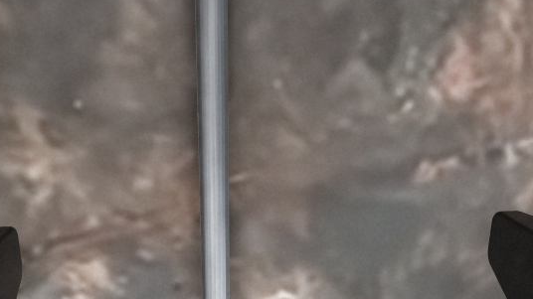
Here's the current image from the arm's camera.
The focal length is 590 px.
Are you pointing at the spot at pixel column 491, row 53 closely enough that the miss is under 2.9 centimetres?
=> no
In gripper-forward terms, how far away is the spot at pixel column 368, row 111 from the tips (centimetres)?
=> 1.7 centimetres
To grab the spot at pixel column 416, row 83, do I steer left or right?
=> right
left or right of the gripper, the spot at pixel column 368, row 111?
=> right
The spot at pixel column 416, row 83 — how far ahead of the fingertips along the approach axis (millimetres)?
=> 17 millimetres
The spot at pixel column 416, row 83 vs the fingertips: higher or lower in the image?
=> higher
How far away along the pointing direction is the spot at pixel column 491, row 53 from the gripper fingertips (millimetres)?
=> 17 millimetres
